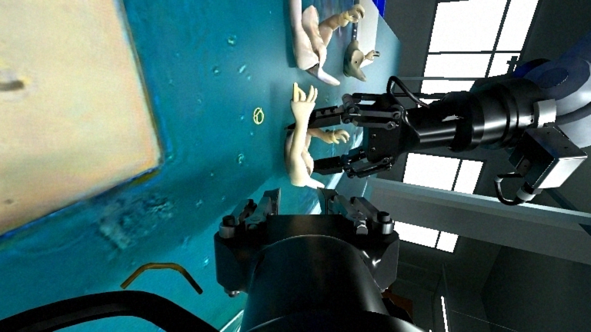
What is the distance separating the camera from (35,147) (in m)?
0.083

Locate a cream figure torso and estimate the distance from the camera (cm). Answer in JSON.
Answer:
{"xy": [317, 38], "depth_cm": 25.4}

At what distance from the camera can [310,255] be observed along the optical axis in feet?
0.258

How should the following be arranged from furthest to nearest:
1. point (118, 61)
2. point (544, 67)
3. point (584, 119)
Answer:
point (544, 67) → point (584, 119) → point (118, 61)

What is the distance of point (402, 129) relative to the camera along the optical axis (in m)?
0.261

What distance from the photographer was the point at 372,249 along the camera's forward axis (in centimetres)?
10.8

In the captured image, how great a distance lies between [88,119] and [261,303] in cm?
9.8

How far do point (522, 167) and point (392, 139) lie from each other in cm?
12.5

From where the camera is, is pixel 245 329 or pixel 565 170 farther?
pixel 565 170

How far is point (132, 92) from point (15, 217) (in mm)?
62

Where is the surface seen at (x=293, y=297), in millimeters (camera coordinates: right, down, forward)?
(-1, 34, 62)

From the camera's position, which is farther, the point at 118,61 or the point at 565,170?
the point at 565,170

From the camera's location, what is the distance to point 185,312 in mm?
58

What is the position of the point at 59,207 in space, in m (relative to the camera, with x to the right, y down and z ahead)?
(-0.091, 0.016, 0.092)

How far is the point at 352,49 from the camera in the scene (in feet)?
1.470

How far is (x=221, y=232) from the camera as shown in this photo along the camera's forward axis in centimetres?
11.5

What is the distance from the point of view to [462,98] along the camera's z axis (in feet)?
0.814

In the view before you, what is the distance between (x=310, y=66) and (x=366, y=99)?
7.0 cm
